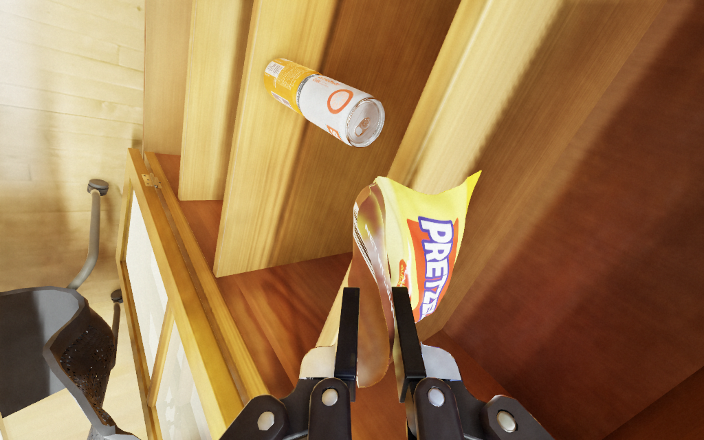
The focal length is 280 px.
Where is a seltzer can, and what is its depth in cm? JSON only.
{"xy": [344, 109], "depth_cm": 28.9}
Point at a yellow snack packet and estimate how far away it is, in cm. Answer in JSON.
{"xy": [402, 234], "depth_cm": 13.1}
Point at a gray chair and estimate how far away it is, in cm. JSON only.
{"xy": [64, 342], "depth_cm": 61.2}
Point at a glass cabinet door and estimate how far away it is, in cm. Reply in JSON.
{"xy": [159, 296], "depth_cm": 63.2}
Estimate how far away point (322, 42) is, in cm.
43.9
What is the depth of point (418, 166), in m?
0.221
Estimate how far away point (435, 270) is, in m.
0.148
